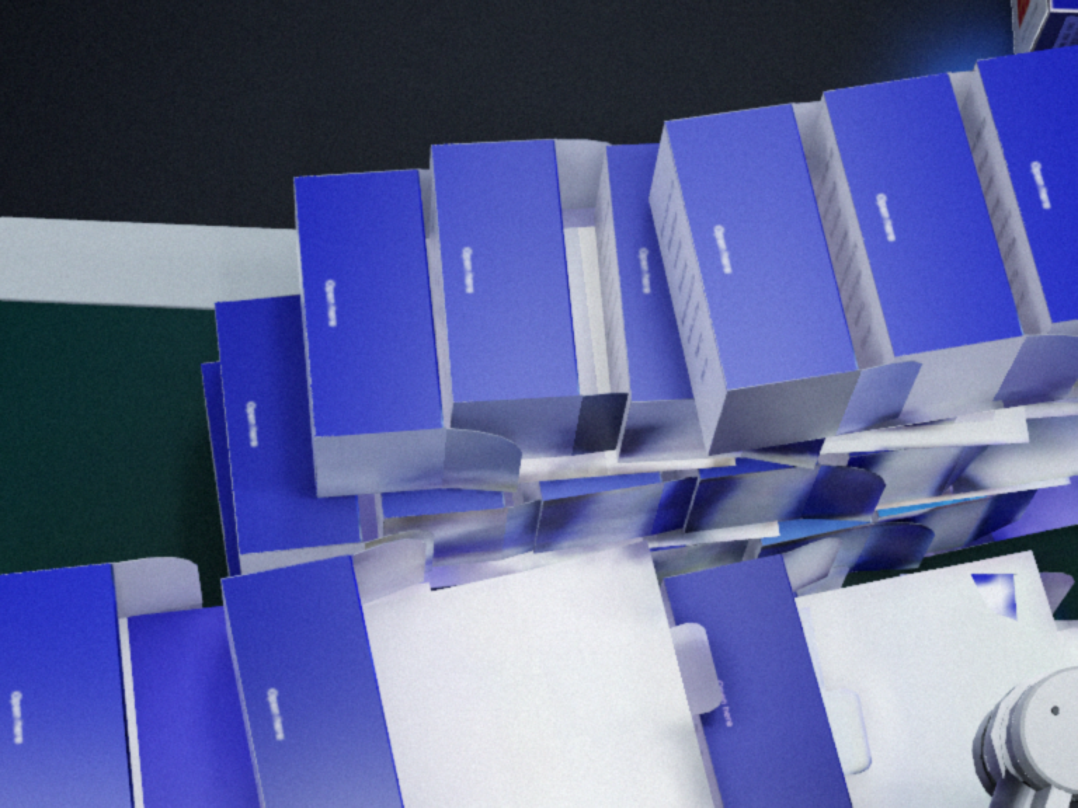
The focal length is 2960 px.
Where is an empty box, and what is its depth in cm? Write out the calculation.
Location: (477, 536)
Edge pixels: (377, 527), (537, 527)
Apparent span = 537 - 377 = 160 px
Real span ≈ 7.7 cm
Depth = focal length · real span / apparent span = 2960 · 7.7 / 160 = 142.4 cm
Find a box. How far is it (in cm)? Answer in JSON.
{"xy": [397, 358], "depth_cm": 126.6}
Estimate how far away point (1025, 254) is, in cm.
122.7
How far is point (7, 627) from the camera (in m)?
1.211
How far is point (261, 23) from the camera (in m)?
1.580
